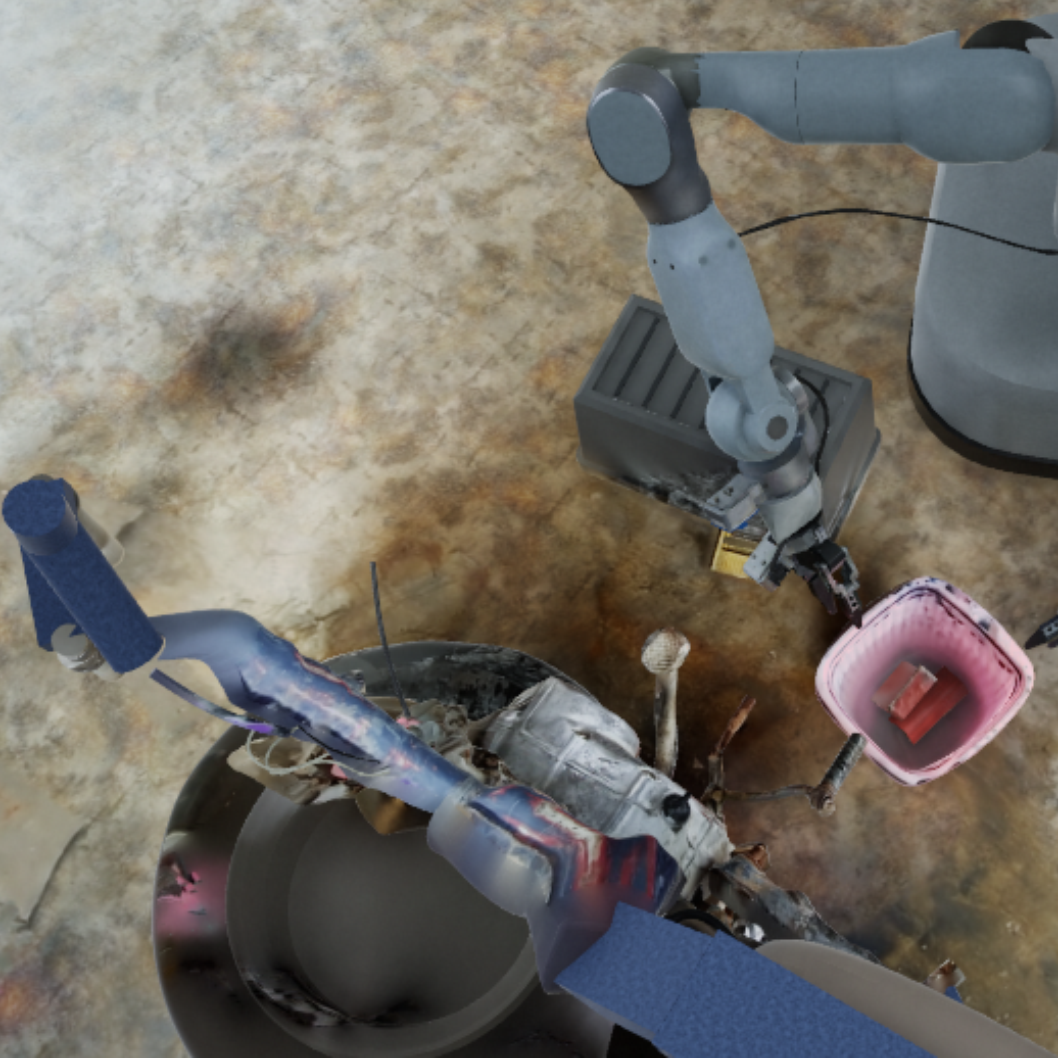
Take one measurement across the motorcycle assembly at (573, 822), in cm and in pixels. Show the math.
True span ≈ 20.5 cm
Edges: (484, 894), (647, 764)
Span in pixels = √((647 − 484)² + (894 − 764)²) = 208 px
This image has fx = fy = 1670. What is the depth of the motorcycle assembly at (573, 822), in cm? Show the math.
Distance from the camera = focal length × true span / span in pixels = 1670 × 20.5 / 208 = 164.6 cm
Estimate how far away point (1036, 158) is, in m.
2.06
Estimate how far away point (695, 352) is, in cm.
172.6
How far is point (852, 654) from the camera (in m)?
1.98
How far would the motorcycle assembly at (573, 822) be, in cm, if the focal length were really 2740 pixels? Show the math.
Distance from the camera = focal length × true span / span in pixels = 2740 × 20.5 / 208 = 270.0 cm
